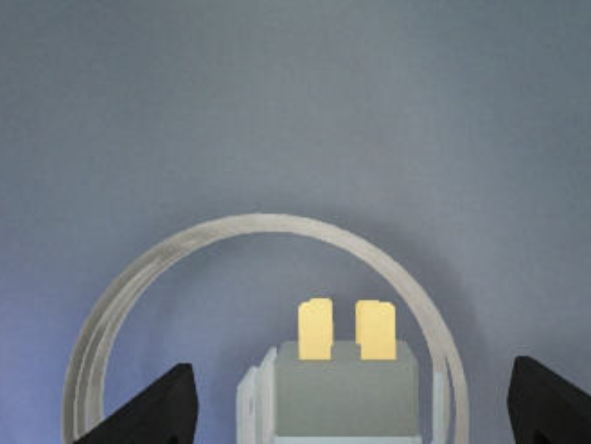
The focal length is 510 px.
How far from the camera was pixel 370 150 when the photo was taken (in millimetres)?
123

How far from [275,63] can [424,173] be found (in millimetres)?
45

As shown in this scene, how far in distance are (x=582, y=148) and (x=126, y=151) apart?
0.360ft

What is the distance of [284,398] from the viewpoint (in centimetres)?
10.0

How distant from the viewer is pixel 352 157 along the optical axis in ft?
0.404

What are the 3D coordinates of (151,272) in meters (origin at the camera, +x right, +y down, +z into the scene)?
(-0.031, 0.011, 0.111)

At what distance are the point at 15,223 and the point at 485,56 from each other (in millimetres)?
122

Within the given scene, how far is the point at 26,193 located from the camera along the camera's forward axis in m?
0.130

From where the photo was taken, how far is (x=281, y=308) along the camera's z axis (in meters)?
0.124

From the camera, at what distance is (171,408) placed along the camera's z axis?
99mm

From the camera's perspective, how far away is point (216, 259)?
0.125 meters

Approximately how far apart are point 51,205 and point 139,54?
0.141 ft

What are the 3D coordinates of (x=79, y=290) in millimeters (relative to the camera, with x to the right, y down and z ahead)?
(-53, 17, 128)

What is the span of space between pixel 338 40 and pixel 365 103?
0.65 inches

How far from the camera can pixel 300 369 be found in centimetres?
10.0

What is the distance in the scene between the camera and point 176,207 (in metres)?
0.127

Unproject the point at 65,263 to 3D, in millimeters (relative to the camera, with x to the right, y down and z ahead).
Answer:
(-56, 10, 129)

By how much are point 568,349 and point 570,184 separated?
0.039 meters
